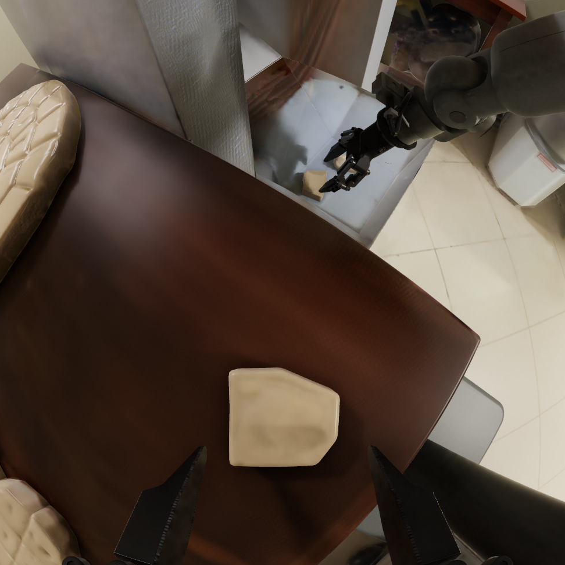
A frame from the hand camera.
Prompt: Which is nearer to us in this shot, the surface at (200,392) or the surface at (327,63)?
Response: surface at (200,392)

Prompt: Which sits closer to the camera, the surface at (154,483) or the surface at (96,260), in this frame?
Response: surface at (154,483)

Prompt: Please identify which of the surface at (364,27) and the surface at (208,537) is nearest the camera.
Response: surface at (208,537)

